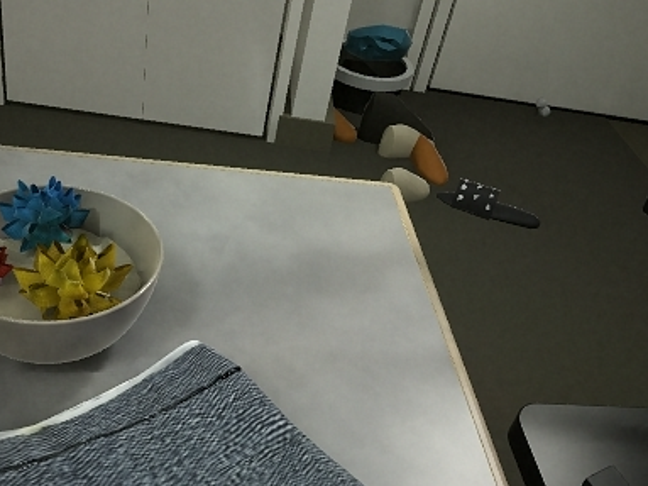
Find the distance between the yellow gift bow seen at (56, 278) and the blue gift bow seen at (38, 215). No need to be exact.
Straight line: 8 cm.
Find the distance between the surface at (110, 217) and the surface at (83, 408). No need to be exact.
Straight line: 16 cm.
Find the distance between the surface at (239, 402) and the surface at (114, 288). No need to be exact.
Straight line: 12 cm.
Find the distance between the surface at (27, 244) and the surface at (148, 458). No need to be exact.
Straight line: 19 cm.
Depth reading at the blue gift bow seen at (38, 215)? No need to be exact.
I'd say 53 cm.
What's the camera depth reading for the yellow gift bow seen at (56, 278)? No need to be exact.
Estimated at 48 cm.
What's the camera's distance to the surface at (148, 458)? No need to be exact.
I'd estimate 45 cm.
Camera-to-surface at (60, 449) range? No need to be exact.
Roughly 44 cm from the viewpoint.
